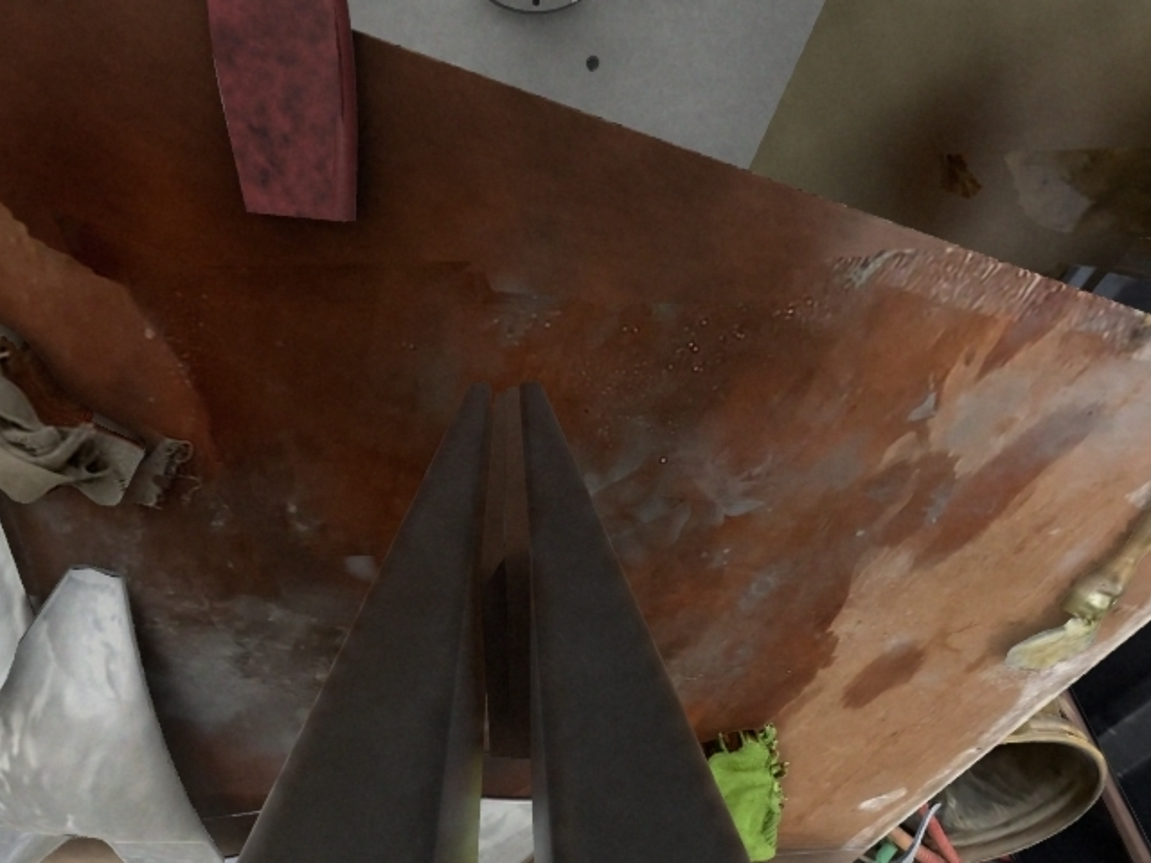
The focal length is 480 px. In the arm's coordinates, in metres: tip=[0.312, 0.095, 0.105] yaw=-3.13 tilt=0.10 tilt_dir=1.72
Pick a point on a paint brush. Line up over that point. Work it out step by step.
Paint brush: at (1097, 583)
Spot straight below the gripper: (502, 298)
Error right in the picture ≈ 0.348 m
Error up in the picture ≈ -0.169 m
Picture right, in the arm's axes = (cos(yaw), sin(yaw)) = (cos(-3.13), sin(-3.13)) = (-1.000, -0.012)
Picture up, in the arm's axes = (-sin(yaw), cos(yaw)) = (0.012, -1.000)
Move = error right × picture right + error up × picture up = 0.348 × (-1.000, -0.012) + (-0.169) × (0.012, -1.000) = (-0.350, 0.165) m
Goal = tip + move = (0.312, 0.095) + (-0.350, 0.165) = (-0.038, 0.260) m
Distance to move = √((-0.350)² + 0.165²) = 0.387 m
Already lined up (within 0.02 m)? 0.387 ≥ 0.02, so no
